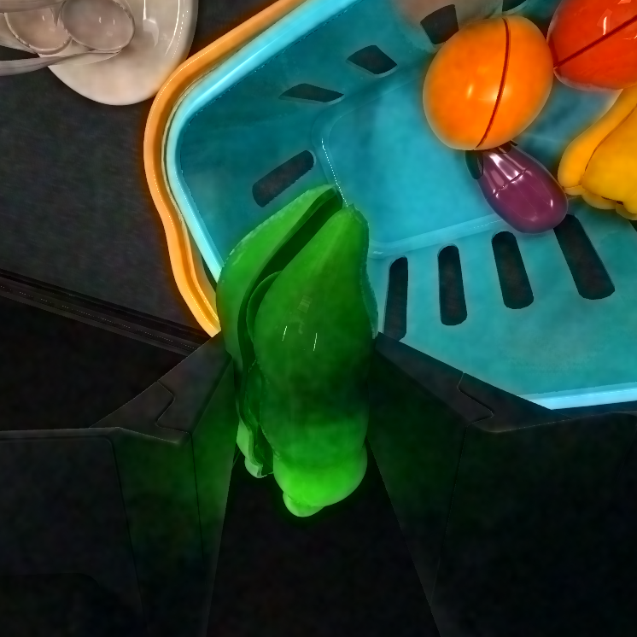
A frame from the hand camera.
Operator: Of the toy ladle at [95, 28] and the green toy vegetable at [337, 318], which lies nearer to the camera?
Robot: green toy vegetable
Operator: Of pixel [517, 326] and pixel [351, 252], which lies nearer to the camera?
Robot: pixel [351, 252]
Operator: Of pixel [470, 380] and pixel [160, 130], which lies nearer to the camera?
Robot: pixel [470, 380]
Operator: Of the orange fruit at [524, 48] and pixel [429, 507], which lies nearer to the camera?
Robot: pixel [429, 507]
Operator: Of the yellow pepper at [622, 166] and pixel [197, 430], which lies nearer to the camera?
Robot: pixel [197, 430]
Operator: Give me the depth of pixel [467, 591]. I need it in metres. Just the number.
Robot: 0.066
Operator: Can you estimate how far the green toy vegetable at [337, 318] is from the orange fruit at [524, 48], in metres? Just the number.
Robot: 0.187
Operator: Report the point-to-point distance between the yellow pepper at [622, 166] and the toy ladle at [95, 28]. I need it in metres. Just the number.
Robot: 0.288
